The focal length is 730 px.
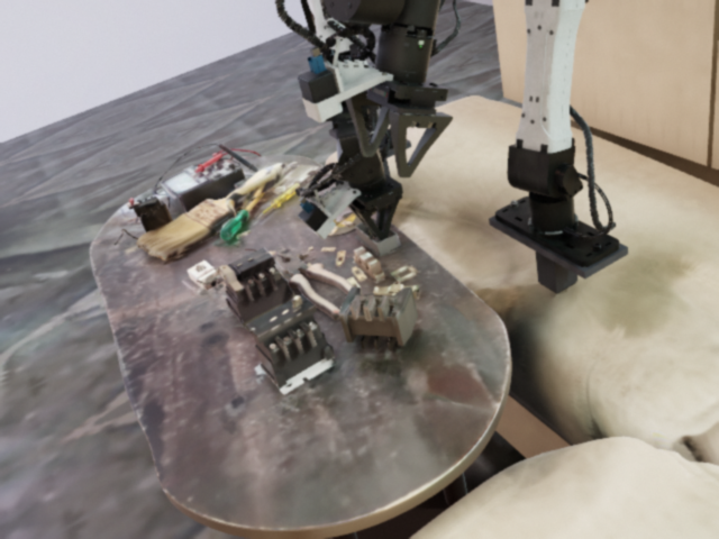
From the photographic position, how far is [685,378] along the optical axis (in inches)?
36.21

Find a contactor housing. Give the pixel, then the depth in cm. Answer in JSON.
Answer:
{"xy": [358, 320], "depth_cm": 94.1}

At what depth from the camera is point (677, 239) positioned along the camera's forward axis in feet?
3.804

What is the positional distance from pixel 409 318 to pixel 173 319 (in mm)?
393

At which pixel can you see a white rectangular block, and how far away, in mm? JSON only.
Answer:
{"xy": [208, 281], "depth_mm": 1169}

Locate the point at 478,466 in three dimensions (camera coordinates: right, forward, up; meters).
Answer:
(0.230, 1.413, -0.382)

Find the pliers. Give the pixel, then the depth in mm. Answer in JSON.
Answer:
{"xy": [300, 283], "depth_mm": 1098}

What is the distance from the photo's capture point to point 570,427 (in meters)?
1.044

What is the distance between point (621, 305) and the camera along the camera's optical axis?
3.490 feet

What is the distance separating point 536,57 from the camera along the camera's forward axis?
0.933 m

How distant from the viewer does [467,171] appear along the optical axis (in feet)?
5.063

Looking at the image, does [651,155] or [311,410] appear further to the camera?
[651,155]

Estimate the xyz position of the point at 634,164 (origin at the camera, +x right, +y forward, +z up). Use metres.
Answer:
(0.525, 1.394, 0.201)

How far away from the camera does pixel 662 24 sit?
1295 mm

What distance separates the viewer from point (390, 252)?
113.7 cm

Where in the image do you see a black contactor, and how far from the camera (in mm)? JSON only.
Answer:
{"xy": [296, 354], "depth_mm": 923}

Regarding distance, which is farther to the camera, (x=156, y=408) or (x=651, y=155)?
(x=651, y=155)

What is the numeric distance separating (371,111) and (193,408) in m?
0.451

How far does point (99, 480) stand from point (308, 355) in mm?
915

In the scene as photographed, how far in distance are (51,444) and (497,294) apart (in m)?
1.163

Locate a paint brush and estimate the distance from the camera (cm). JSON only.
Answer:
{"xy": [184, 230], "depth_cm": 130.1}

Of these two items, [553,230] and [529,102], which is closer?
[529,102]
